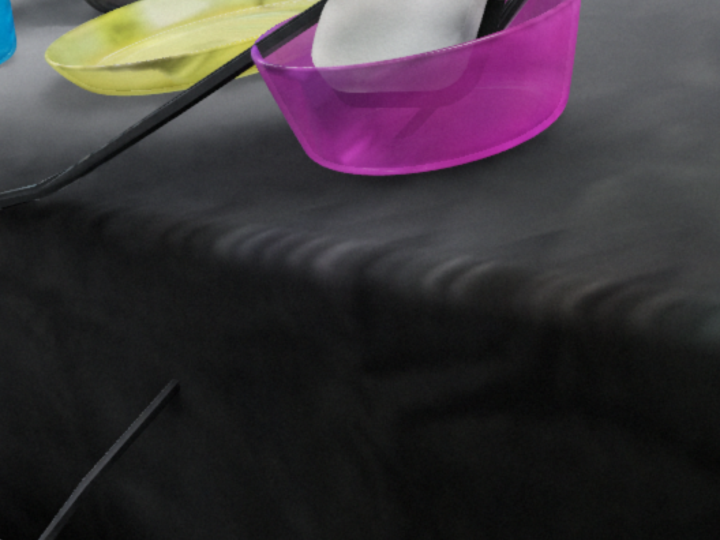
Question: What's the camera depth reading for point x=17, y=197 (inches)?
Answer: 18.7 in.

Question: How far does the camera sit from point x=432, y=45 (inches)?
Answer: 16.6 in.

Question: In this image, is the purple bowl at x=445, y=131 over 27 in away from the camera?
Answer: No.

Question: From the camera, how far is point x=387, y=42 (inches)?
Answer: 16.9 in.

